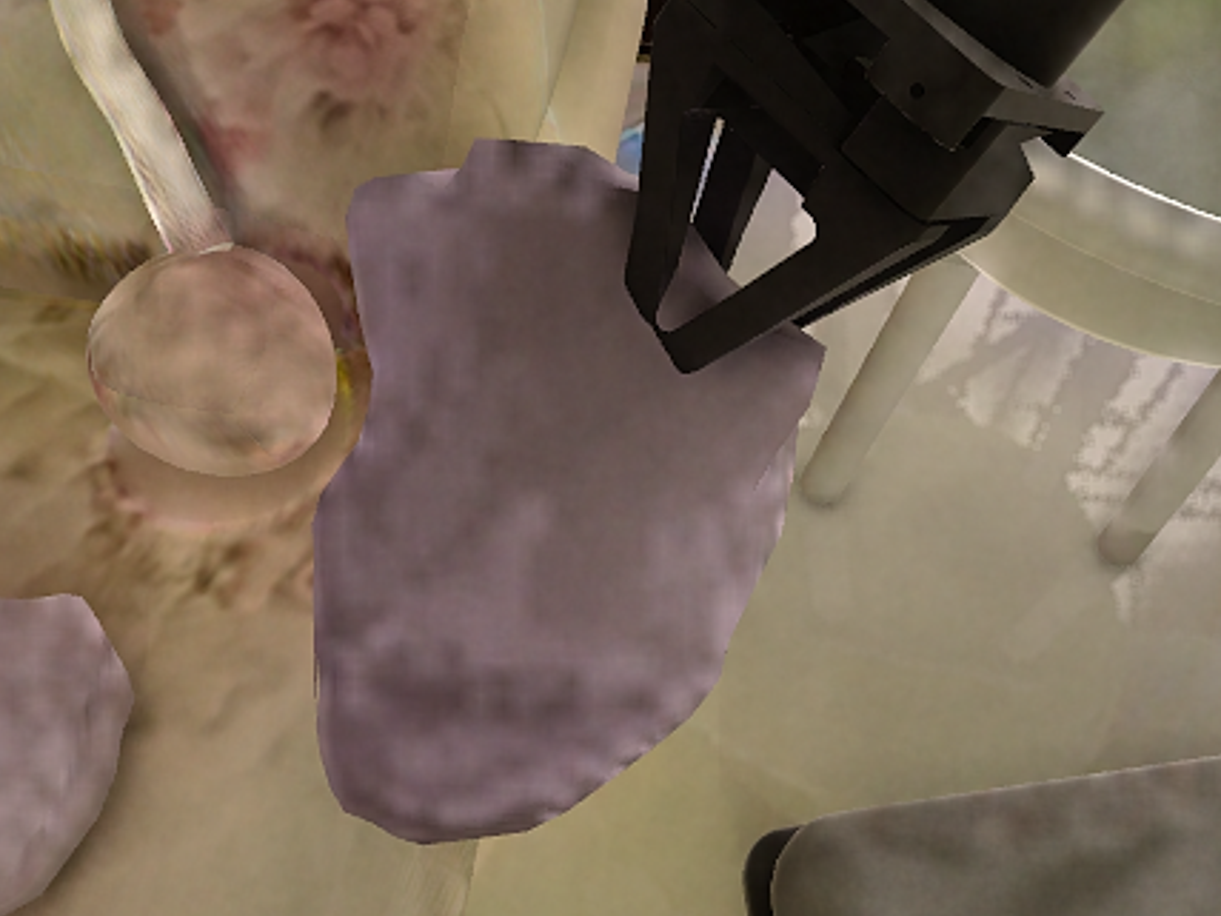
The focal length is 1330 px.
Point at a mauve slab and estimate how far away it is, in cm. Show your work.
Position in the image: (537, 560)
Edges: (525, 832), (600, 157)
Apparent size = √((600 - 525)² + (832 - 157)²) = 679 px
True size ≈ 14.6 cm
Depth = focal length · true size / apparent size = 1330 · 14.6 / 679 = 28.6 cm
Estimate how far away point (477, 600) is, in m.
0.297
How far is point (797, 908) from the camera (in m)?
0.647
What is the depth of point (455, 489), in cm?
29.8
